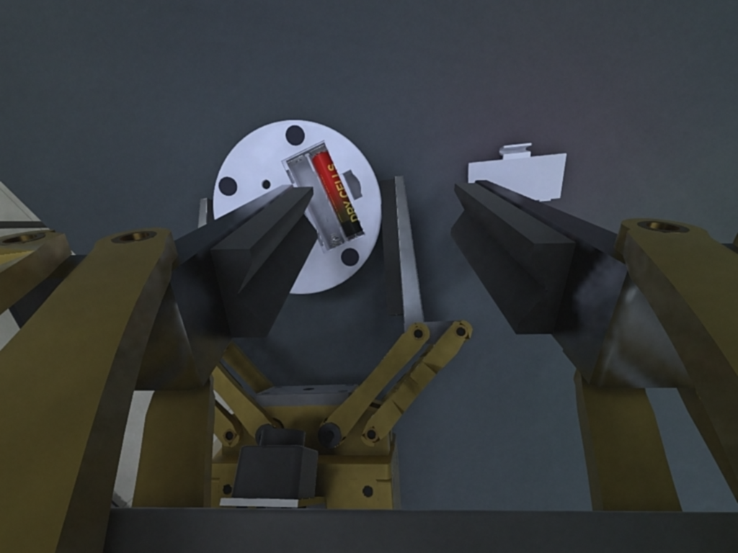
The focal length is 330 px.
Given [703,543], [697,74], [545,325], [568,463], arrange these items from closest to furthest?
[703,543] → [545,325] → [697,74] → [568,463]

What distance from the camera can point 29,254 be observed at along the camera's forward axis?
0.045 m

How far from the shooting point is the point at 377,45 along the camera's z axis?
17.8 centimetres

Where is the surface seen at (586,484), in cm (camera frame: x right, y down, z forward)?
(14.1, 13.5, 21.1)

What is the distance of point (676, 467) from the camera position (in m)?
0.202

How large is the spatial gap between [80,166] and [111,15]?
0.302ft

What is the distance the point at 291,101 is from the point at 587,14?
16.0 centimetres

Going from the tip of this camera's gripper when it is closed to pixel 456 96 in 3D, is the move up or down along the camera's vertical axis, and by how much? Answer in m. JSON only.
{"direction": "up", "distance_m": 0.072}

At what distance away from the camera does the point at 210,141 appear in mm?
199

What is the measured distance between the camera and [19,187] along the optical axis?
220 millimetres

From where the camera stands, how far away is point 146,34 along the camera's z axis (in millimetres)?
192

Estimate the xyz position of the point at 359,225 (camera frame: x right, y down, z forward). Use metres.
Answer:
(-0.005, -0.027, 0.168)

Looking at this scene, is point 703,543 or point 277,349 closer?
point 703,543

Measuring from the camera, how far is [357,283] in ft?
0.671

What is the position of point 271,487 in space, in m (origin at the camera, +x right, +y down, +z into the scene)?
(-0.033, 0.072, 0.110)

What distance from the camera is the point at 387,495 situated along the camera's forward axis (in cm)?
13.2

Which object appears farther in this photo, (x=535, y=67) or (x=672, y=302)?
(x=535, y=67)

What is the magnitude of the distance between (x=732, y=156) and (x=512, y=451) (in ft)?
0.673

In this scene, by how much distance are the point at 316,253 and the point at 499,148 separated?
116 mm

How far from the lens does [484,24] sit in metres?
0.171

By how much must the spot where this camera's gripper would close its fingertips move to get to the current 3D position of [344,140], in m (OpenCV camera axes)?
(-0.018, -0.039, 0.028)

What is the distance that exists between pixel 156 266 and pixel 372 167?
0.543 feet

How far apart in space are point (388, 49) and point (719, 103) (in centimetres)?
17.1

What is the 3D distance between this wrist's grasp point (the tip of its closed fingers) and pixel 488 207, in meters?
0.051

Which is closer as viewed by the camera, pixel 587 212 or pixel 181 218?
pixel 587 212

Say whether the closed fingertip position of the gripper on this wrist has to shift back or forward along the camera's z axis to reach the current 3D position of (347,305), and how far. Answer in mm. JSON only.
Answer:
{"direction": "forward", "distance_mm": 80}

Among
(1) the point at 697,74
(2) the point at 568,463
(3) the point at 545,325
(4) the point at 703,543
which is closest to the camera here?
(4) the point at 703,543
